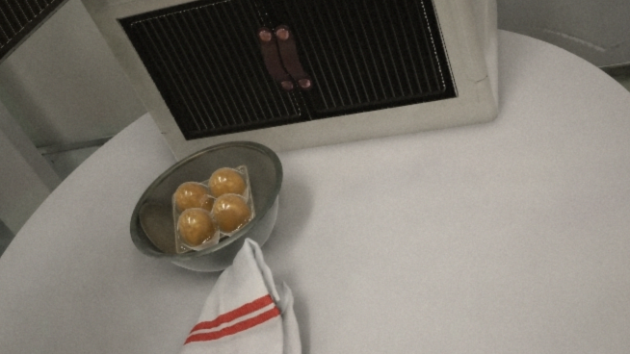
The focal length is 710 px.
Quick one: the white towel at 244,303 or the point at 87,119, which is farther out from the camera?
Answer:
the point at 87,119
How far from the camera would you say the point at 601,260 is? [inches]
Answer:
27.5 inches
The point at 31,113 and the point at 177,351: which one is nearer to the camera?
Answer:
the point at 177,351
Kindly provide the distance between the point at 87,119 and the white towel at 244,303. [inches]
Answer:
34.6 inches
